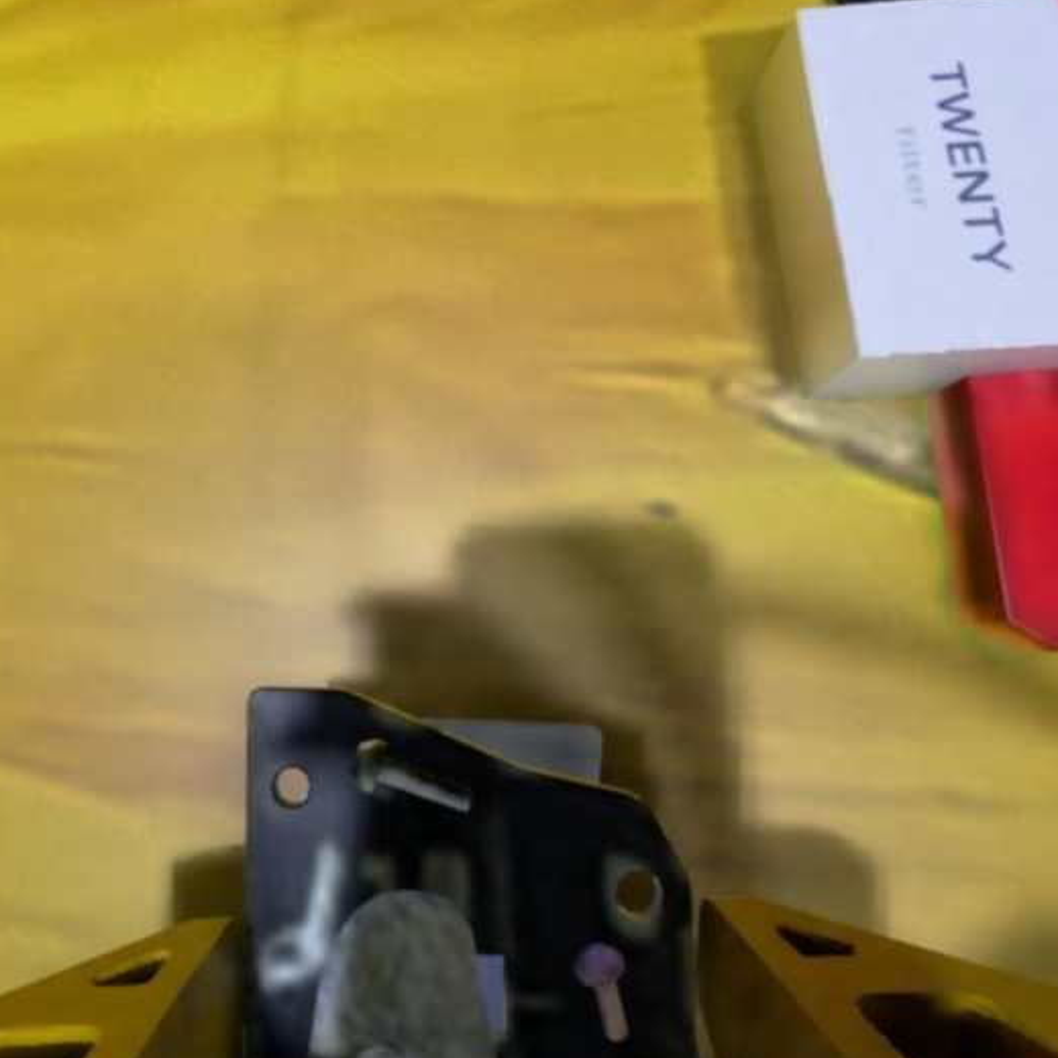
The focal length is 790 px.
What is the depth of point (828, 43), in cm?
13.5
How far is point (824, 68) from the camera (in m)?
0.134
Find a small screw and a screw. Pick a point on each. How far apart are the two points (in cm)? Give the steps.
Small screw: pixel (600, 969), depth ≈ 8.0 cm
Screw: pixel (427, 783), depth ≈ 8.6 cm
Difference across the image ≈ 2.4 cm
Depth difference = 8.6 - 8.0 = 0.6 cm
Total distance = sqrt(difference across the image^2 + depth difference^2) = sqrt(2.4^2 + 0.6^2) = 2.5 cm
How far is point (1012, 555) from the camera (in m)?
0.122
